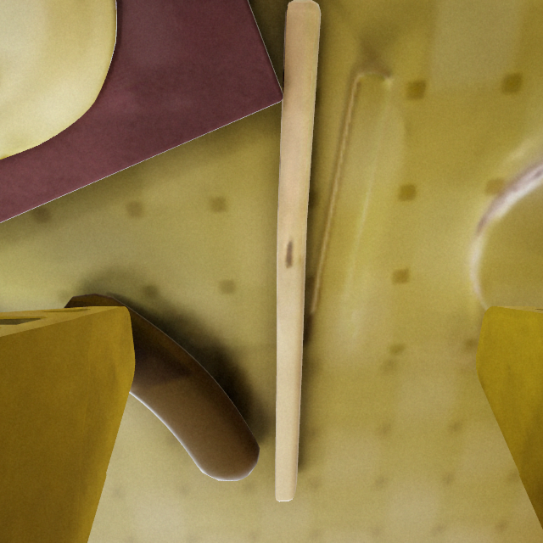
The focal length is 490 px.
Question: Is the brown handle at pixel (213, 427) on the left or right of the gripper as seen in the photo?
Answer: Confirmed: left.

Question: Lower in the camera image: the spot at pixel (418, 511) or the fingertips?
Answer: The spot at pixel (418, 511) is lower in the camera image.

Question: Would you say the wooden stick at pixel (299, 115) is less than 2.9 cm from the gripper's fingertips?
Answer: nope

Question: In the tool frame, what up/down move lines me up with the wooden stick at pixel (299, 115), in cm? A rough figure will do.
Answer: You'd move 4 cm up.

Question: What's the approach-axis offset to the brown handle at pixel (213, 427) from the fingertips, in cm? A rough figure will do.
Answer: Estimated 3 cm.

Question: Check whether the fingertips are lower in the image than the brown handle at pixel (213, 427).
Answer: Nope.

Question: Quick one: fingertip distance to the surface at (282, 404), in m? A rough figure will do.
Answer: Something like 0.05 m.

